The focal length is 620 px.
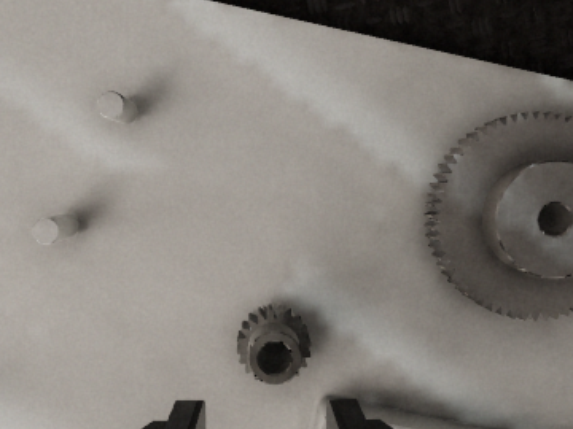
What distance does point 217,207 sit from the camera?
19.1cm

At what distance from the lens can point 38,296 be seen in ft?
0.62

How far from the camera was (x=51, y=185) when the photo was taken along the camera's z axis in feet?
0.62

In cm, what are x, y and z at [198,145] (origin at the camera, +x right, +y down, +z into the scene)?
(-2.7, -2.1, 18.9)

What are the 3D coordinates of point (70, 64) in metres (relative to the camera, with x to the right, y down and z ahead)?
(-0.066, -0.046, 0.186)

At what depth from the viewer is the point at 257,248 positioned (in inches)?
7.56

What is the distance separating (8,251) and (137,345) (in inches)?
1.94

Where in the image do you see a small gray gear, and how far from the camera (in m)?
[265,324], 0.182 m

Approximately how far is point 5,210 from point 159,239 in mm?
48

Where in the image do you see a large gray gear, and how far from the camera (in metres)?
(505, 239), 0.174 metres

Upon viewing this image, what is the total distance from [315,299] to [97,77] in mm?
96

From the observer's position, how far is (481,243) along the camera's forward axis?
0.606 feet

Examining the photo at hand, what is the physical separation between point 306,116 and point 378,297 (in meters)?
0.06

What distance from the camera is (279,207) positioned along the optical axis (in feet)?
0.63

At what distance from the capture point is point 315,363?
0.20 m

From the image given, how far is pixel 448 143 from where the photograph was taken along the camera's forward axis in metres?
0.19
